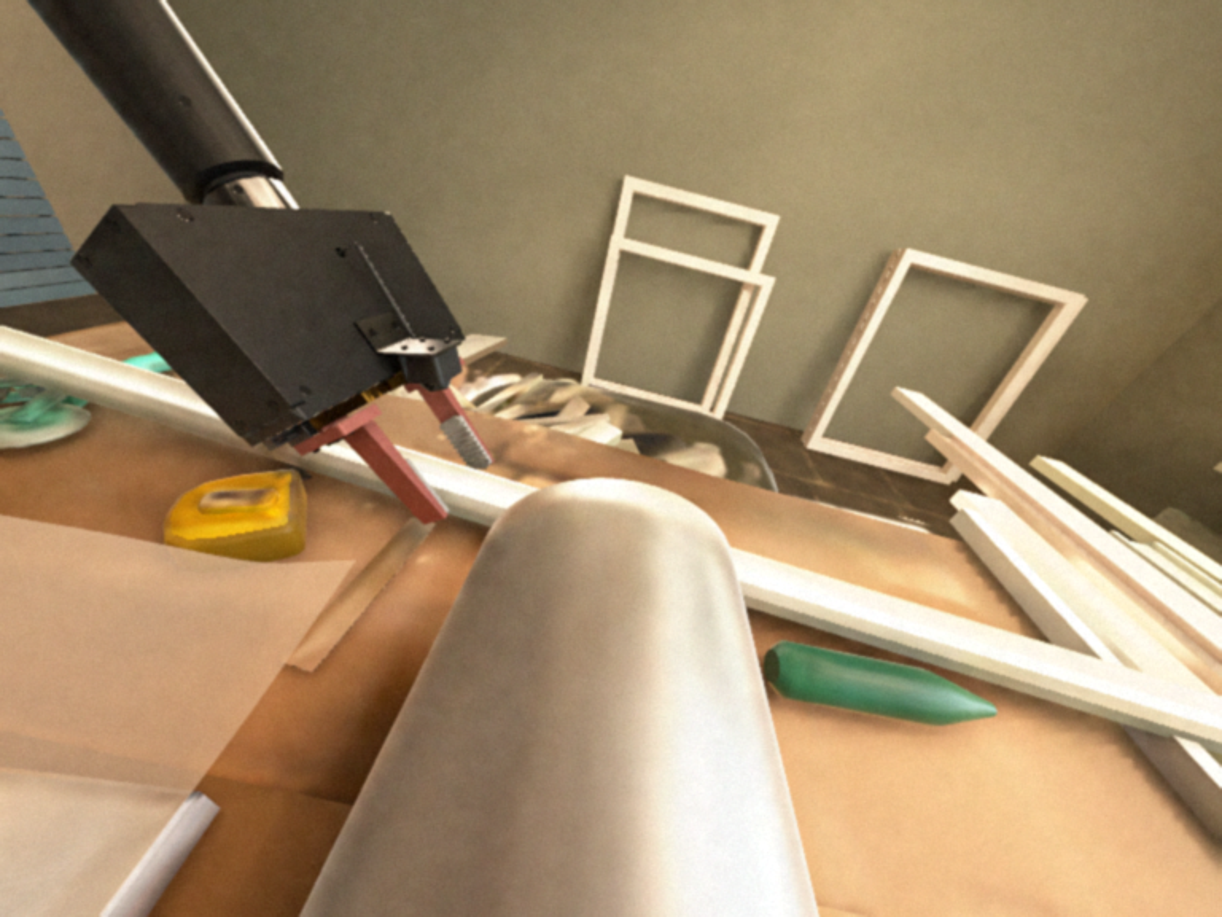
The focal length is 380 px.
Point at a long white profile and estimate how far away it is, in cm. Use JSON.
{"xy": [775, 581], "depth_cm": 24.2}
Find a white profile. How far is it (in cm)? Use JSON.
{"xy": [907, 398], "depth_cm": 74.2}
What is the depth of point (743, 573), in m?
0.242
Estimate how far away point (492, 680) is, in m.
0.102
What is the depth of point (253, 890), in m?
0.127
